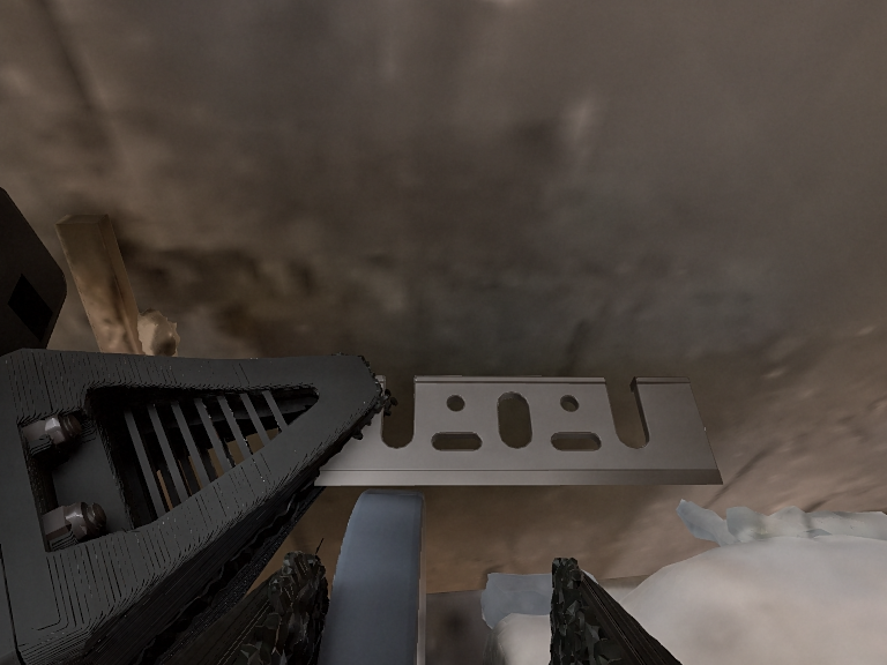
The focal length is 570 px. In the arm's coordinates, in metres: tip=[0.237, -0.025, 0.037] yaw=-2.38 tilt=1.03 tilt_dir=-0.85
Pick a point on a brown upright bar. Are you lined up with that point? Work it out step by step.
Brown upright bar: at (104, 258)
Where the gripper would land if lowered straight down: (421, 647)
Error right in the image ≈ -0.130 m
Error up in the image ≈ 0.133 m
Image right, in the arm's axes = (cos(yaw), sin(yaw)) = (cos(-2.38), sin(-2.38)) = (-0.724, -0.690)
Image up, in the arm's axes = (-sin(yaw), cos(yaw)) = (0.690, -0.724)
Move = error right · image right + error up · image up = -0.130 · (-0.724, -0.690) + 0.133 · (0.690, -0.724) = (0.186, -0.007) m
Target = tip + move = (0.237, -0.025) + (0.186, -0.007) = (0.423, -0.032) m
Length of the move = √(0.186² + (-0.007)²) = 0.186 m
Lined up (within 0.02 m)? 0.186 ≥ 0.02, so no
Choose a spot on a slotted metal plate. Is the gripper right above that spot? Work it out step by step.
Slotted metal plate: at (662, 458)
Where the gripper would land if lowered straight down: (421, 647)
Error right in the image ≈ 0.053 m
Error up in the image ≈ 0.038 m
Image right, in the arm's axes = (cos(yaw), sin(yaw)) = (cos(-2.38), sin(-2.38)) = (-0.724, -0.690)
Image up, in the arm's axes = (-sin(yaw), cos(yaw)) = (0.690, -0.724)
Move = error right · image right + error up · image up = 0.053 · (-0.724, -0.690) + 0.038 · (0.690, -0.724) = (-0.012, -0.064) m
Target = tip + move = (0.237, -0.025) + (-0.012, -0.064) = (0.225, -0.089) m
Length of the move = √((-0.012)² + (-0.064)²) = 0.065 m
Lined up (within 0.02 m)? 0.065 ≥ 0.02, so no
